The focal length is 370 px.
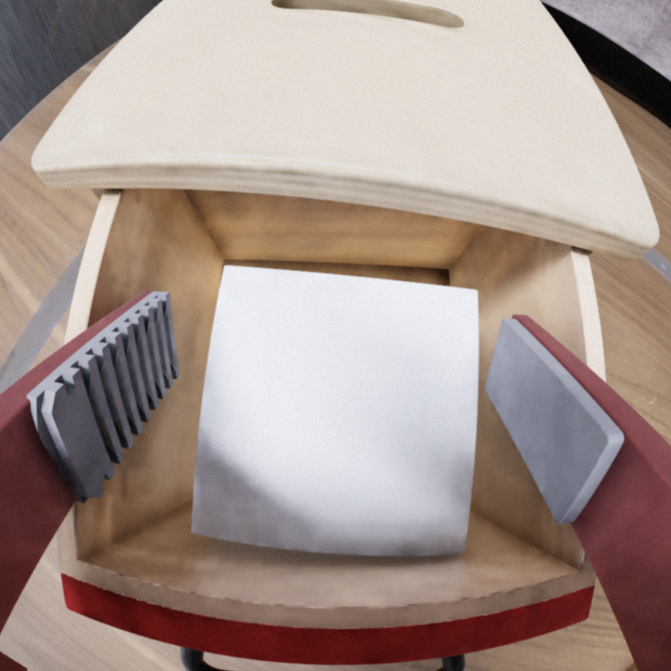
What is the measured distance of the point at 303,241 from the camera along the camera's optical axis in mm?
140

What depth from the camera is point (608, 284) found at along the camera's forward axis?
0.593 feet

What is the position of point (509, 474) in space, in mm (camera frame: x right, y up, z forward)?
(50, -41, 94)

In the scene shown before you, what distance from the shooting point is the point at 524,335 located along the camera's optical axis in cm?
6.5

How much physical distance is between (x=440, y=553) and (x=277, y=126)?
9.8cm

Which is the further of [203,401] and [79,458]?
[203,401]

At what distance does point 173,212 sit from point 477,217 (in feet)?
0.280

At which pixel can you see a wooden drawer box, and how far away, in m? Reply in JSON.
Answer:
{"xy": [406, 63], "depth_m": 0.068}

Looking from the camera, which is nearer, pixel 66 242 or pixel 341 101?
pixel 341 101

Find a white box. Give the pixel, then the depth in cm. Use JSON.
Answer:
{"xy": [387, 392], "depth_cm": 8.3}

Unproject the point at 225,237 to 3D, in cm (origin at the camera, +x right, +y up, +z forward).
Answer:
(-4.3, 3.8, 13.8)

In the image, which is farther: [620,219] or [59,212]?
[59,212]

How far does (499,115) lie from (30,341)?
0.767 feet

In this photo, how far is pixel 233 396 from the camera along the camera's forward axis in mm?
81

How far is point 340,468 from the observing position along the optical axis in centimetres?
7.9

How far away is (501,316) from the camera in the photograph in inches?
4.19

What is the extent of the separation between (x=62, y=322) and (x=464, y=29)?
0.726 feet

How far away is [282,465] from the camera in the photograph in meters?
0.078

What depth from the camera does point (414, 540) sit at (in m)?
0.075
